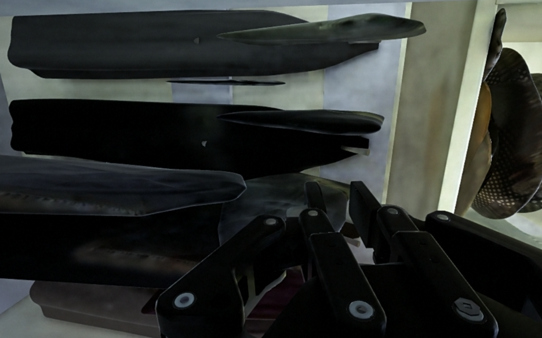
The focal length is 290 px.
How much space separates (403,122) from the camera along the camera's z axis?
54.1 centimetres

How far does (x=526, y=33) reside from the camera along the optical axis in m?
0.43

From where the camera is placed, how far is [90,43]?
607 mm

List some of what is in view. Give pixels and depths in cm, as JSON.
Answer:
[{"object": "grey jacket", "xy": [54, 39], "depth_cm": 62.0}]

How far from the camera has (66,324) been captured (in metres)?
0.78

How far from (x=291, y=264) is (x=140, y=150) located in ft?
2.04

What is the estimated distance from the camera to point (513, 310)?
7.5cm

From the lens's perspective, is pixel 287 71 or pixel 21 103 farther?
pixel 21 103

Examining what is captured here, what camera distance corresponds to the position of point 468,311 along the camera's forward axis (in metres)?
0.07

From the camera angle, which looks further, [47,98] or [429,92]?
[47,98]

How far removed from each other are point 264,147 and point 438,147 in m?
0.32

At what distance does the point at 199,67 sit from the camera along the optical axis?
1.879 ft

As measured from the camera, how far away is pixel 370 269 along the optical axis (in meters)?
0.09

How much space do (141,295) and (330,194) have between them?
0.53 m

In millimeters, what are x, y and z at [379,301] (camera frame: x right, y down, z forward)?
(30, 36, 78)

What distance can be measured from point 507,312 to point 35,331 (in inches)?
40.56

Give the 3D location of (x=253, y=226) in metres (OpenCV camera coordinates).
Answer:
(-0.007, 0.023, 0.115)

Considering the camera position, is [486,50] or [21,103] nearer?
[486,50]
